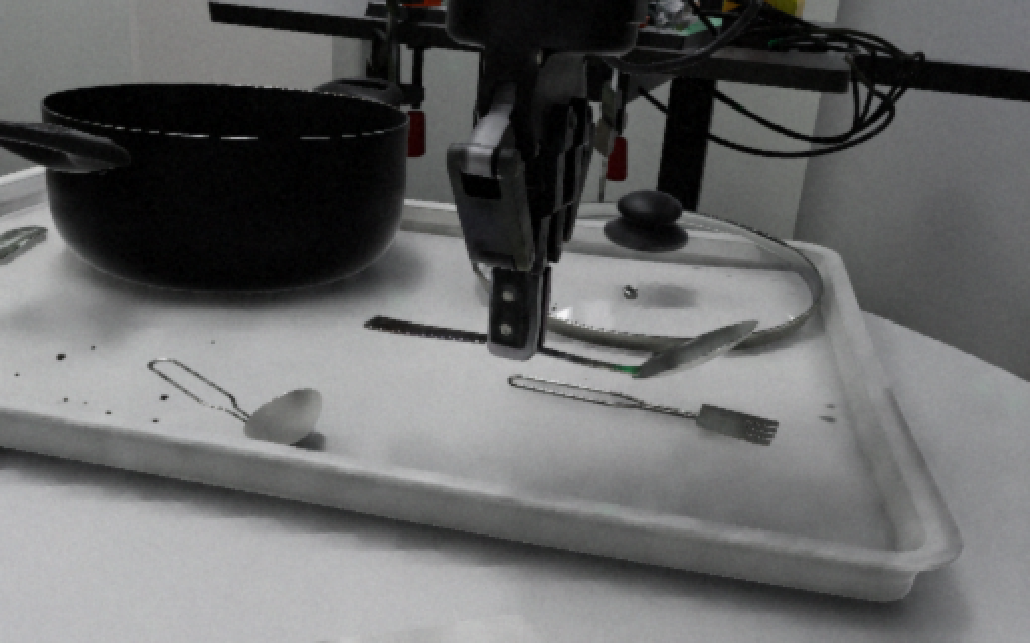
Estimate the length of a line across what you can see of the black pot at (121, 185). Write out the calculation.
Physical size ≈ 22.4 cm
Edges: (48, 193), (406, 181)
Apparent size = √((406 − 48)² + (193 − 181)²) = 358 px
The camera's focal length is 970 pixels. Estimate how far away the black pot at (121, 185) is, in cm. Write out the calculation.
Distance = focal length × physical size ÷ apparent size = 970 × 22.4 ÷ 358 = 60.7 cm
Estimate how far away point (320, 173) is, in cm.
59.4
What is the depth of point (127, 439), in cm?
40.7
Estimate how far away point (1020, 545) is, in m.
0.419
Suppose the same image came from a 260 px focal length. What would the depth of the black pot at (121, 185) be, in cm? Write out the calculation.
Distance = focal length × physical size ÷ apparent size = 260 × 22.4 ÷ 358 = 16.3 cm
